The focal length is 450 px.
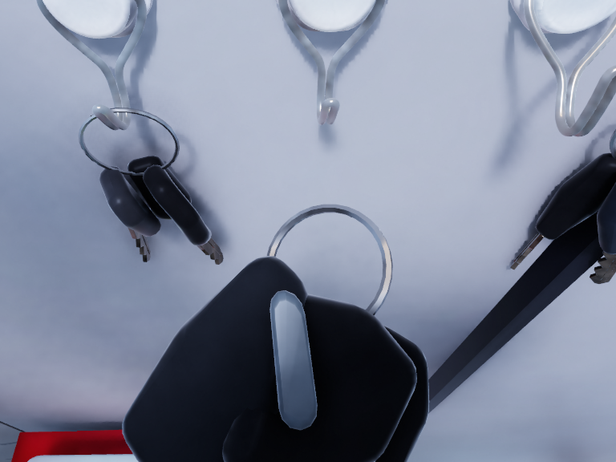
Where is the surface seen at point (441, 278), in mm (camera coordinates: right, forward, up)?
(69, 239, -25)

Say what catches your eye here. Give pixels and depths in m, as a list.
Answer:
- car keys (149, 184): 0.141 m

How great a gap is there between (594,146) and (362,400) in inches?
5.51

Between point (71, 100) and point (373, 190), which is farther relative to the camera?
point (373, 190)

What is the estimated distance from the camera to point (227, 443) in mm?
65

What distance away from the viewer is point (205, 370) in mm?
69

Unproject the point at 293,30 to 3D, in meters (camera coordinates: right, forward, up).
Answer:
(-0.004, 0.114, 0.051)

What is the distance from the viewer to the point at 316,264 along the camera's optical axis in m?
0.221

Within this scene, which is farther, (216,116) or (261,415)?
(216,116)

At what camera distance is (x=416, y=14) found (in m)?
0.118

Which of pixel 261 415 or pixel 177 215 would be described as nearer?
pixel 261 415

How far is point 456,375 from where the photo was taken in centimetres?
33.0

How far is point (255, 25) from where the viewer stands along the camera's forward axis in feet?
0.386

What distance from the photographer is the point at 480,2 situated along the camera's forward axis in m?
0.117

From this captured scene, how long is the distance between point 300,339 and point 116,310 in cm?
22.6

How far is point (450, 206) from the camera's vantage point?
7.38 inches

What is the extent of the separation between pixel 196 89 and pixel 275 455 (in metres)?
0.105

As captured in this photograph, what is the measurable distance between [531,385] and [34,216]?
0.413 metres
